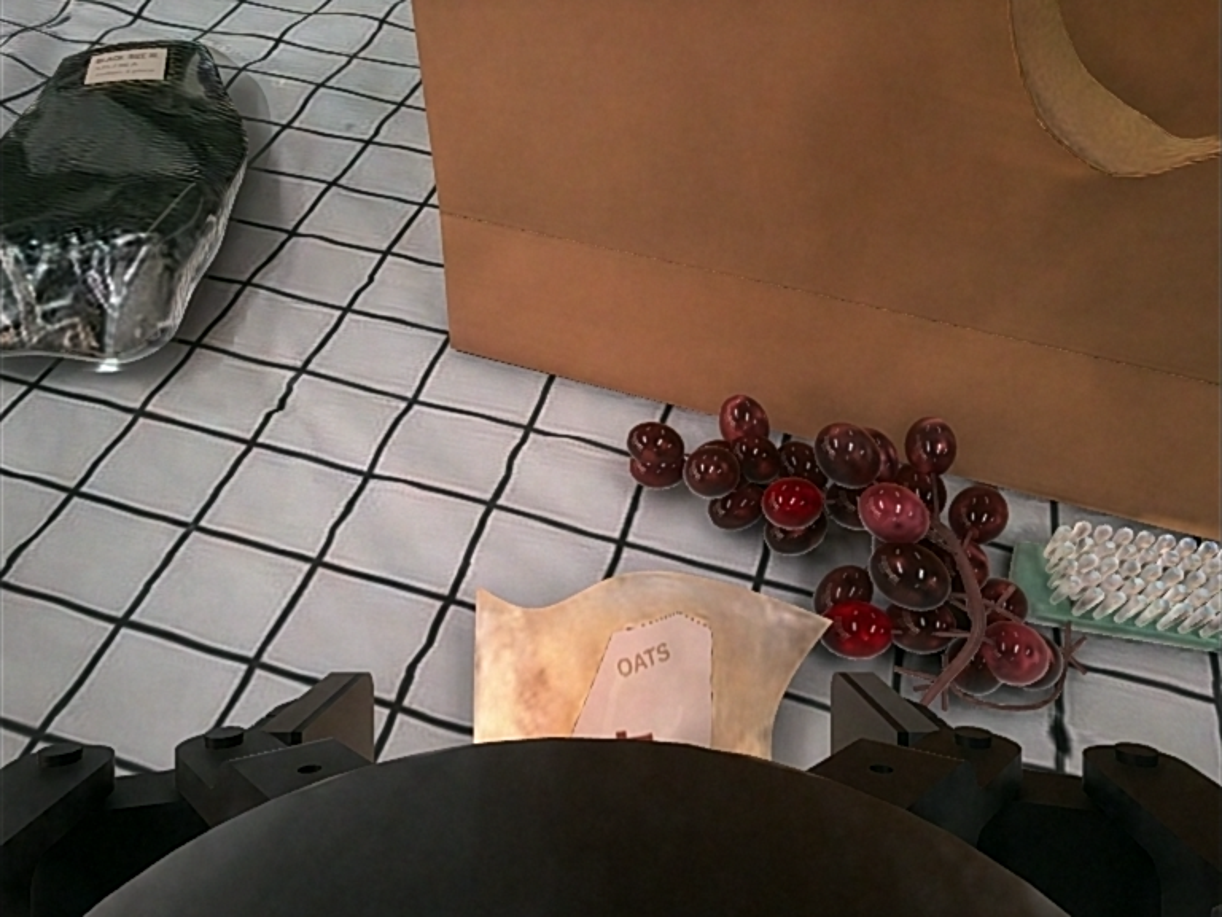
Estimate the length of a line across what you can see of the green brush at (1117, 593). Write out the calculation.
Physical size ≈ 3.4 cm
Endpoints: (1111, 635), (1128, 528)
Apparent size = √((1128 − 1111)² + (635 − 528)²) = 108 px
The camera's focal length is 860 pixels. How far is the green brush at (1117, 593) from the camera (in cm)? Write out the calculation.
Depth = focal length × physical size ÷ apparent size = 860 × 3.4 ÷ 108 = 27.1 cm
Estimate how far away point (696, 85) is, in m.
0.252
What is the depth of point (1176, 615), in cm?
26.0
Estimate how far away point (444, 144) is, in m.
0.290
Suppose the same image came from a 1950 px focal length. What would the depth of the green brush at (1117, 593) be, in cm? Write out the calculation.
Depth = focal length × physical size ÷ apparent size = 1950 × 3.4 ÷ 108 = 61.4 cm
